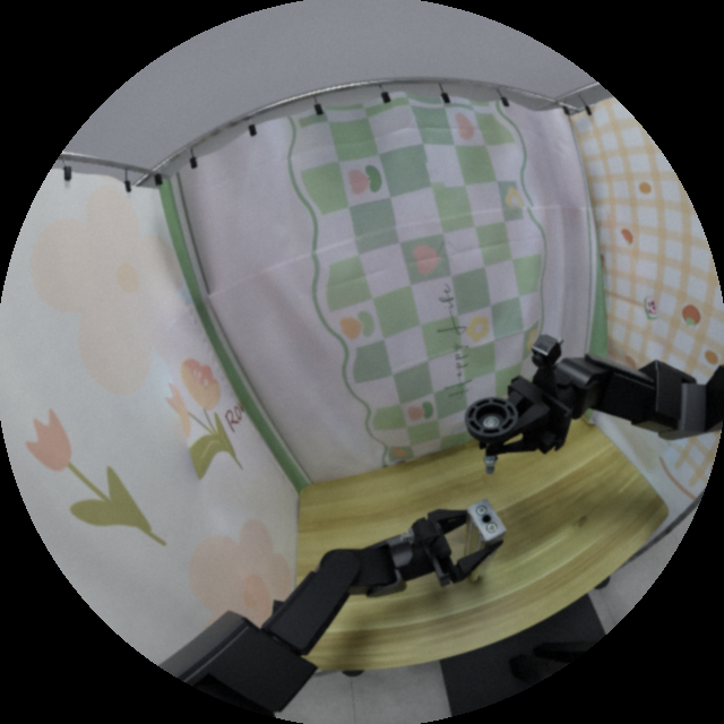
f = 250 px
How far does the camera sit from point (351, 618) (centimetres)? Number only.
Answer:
35.7
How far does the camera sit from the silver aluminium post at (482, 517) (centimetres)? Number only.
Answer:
26.3
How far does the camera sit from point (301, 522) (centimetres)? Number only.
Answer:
63.6
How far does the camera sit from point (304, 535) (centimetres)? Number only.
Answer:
59.1
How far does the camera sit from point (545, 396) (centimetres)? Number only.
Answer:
24.7
